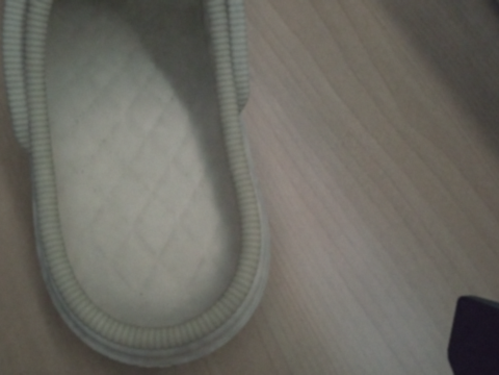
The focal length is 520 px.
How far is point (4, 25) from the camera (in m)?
0.18
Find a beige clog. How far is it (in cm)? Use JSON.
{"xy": [117, 152], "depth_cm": 21.4}
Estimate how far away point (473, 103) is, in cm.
25.7
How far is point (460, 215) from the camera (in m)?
0.24
